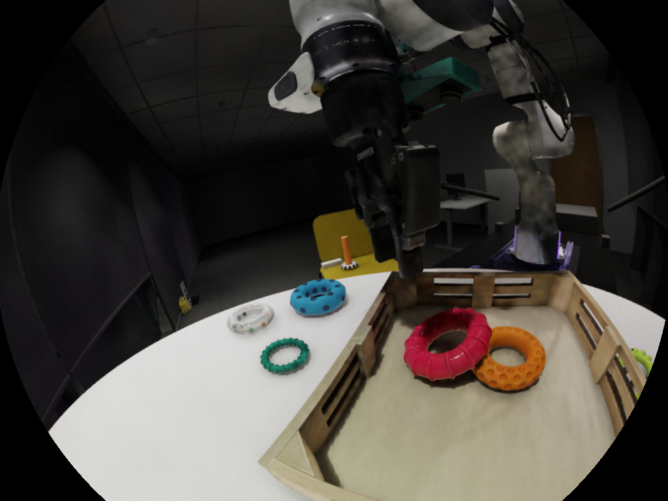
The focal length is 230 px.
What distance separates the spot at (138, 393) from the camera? About 0.194 metres
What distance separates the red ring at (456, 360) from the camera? About 0.167 metres
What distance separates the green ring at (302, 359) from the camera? About 0.251 metres
